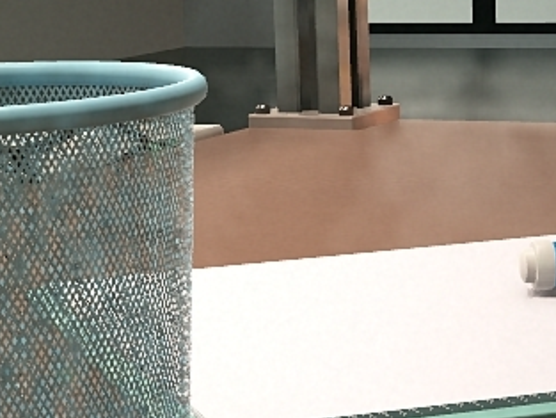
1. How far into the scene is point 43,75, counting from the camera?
45.8 cm.
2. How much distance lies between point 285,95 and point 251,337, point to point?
56.9 cm.
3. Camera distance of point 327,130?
115.1 cm.
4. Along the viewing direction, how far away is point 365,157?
104.1 cm.
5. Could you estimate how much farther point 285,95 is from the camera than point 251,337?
56.0 cm.
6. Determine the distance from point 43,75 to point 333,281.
25.7 cm.
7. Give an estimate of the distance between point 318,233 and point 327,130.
32.5 cm.
